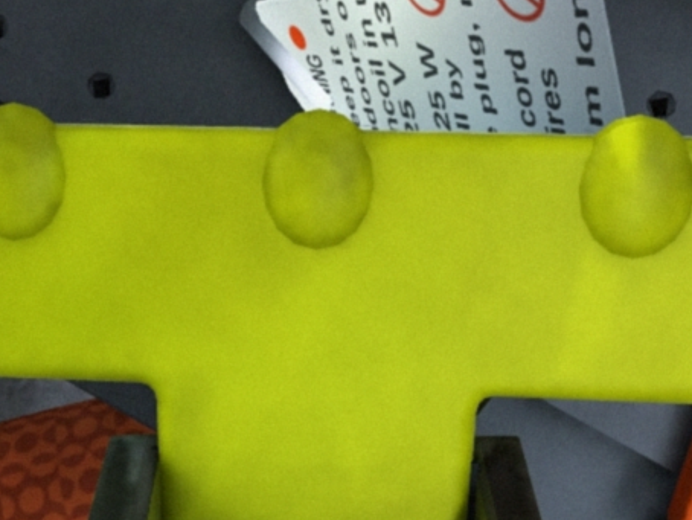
> Could you estimate how far the yellow power strip seen at x=374, y=336 is from the camera?
Roughly 13.1 cm from the viewpoint.
> I need the actual distance from the yellow power strip seen at x=374, y=336 to the surface at x=144, y=23, not the on-screen one.
Estimated: 11.5 cm.
> What distance is there between the surface at x=44, y=189 and the surface at x=567, y=264?
Close to 6.4 cm.
> What is the distance between the camera and the surface at x=564, y=37?
14.7 cm.
> Depth reading at the surface at x=44, y=189?
13.0 cm or so.
